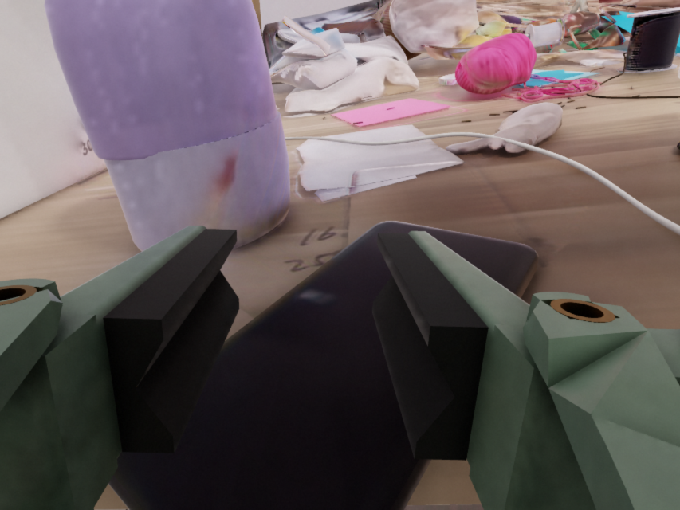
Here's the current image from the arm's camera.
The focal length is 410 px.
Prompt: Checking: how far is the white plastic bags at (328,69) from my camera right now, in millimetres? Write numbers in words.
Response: Five hundred ninety-one millimetres

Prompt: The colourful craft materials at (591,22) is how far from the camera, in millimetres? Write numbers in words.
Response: Seven hundred forty-six millimetres

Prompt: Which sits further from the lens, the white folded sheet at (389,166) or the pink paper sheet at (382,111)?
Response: The pink paper sheet

